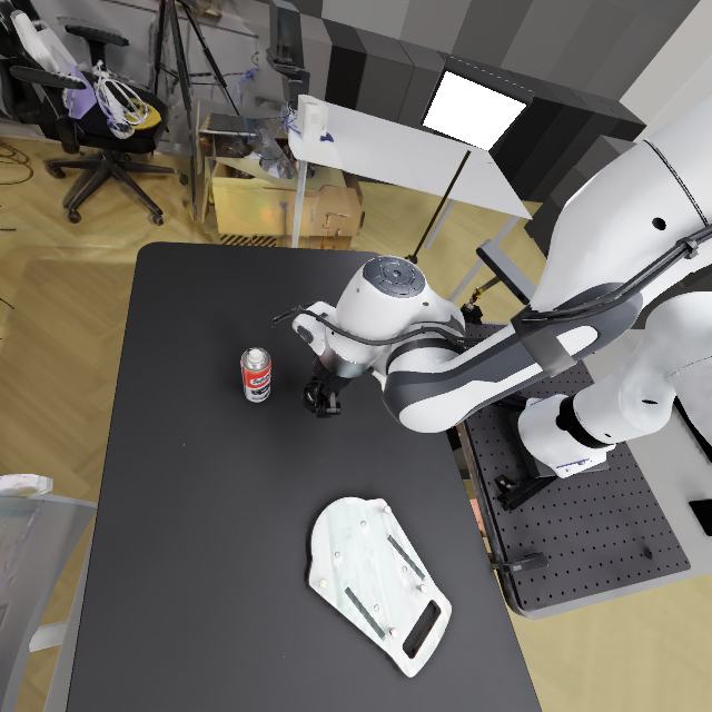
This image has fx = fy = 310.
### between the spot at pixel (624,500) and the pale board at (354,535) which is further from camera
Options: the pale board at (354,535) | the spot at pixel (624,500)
the spot at pixel (624,500)

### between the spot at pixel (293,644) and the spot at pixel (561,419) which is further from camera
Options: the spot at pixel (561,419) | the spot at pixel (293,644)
the spot at pixel (561,419)

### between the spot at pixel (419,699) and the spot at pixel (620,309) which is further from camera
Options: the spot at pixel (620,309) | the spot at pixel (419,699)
the spot at pixel (419,699)

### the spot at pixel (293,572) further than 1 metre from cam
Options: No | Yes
No

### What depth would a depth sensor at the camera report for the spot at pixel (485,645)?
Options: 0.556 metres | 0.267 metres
0.556 metres

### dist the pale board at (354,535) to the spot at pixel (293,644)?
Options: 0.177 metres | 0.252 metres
0.177 metres

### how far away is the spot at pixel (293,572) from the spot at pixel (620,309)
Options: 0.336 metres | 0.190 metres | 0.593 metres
0.593 metres

